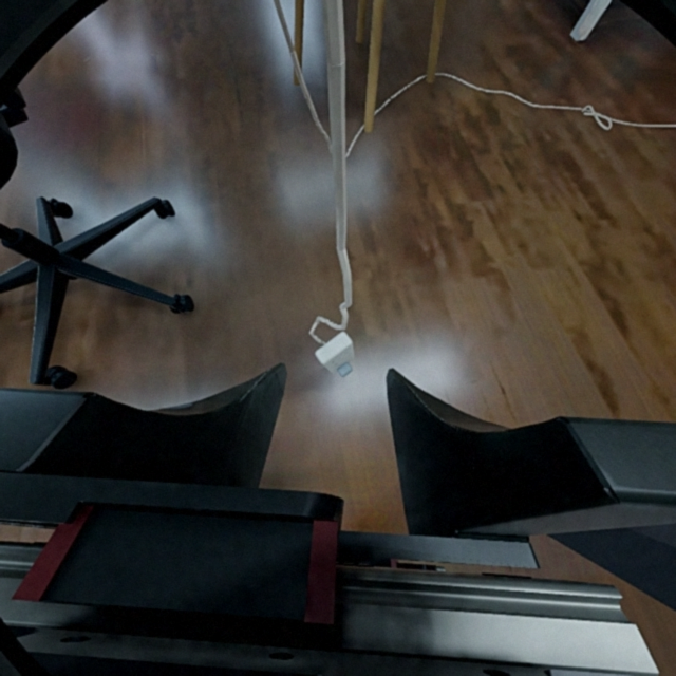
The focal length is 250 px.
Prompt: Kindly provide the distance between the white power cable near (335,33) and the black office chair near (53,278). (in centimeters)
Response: 99.3

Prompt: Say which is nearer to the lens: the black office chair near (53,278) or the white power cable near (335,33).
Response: white power cable

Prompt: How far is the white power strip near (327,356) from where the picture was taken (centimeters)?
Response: 46.0

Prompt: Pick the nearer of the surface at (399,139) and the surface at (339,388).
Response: surface at (339,388)

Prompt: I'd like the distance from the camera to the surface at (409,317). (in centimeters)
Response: 80.3

